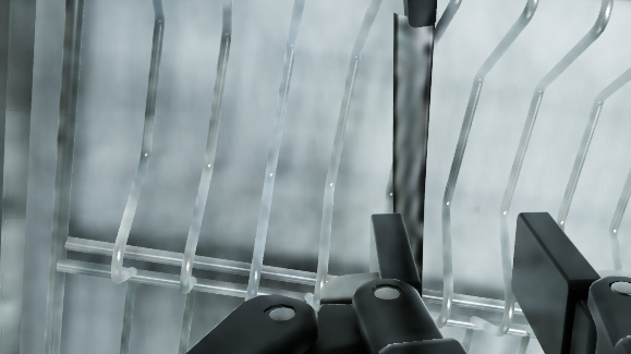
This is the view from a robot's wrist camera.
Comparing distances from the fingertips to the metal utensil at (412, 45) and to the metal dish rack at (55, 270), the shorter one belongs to the metal utensil.
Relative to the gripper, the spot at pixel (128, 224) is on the left.
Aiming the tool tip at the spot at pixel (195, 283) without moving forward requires 8.3 cm to the left and 6.2 cm down.
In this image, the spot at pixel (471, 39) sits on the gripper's right.
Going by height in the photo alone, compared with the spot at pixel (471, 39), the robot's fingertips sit lower.
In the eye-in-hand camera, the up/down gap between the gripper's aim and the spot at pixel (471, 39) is 2.9 cm up.
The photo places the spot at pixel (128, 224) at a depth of 25.2 cm.
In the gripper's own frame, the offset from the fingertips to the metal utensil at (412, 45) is 0.1 cm to the left, 3.4 cm up and 8.8 cm forward.
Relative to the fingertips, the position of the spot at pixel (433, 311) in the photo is lower.
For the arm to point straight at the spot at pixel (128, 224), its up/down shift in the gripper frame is 2.6 cm down.
